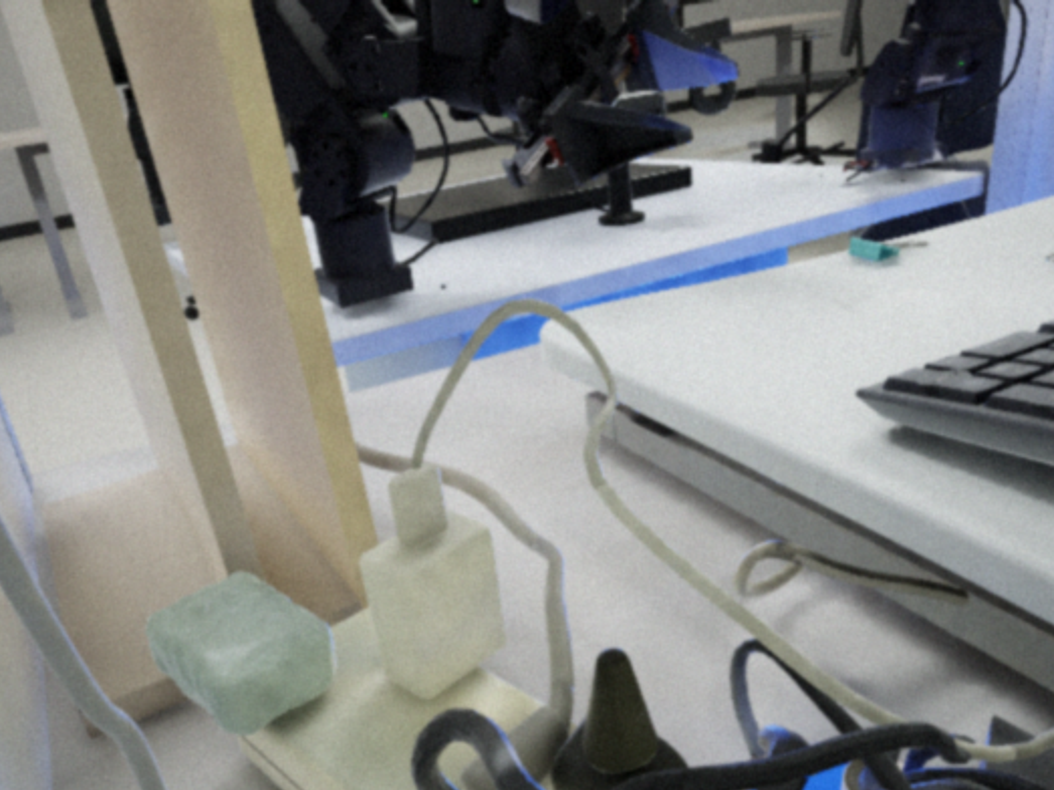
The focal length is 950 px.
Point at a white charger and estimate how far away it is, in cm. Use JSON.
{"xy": [422, 595], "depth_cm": 26.8}
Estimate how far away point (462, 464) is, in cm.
51.5
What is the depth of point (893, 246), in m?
0.57
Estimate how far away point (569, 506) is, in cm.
45.6
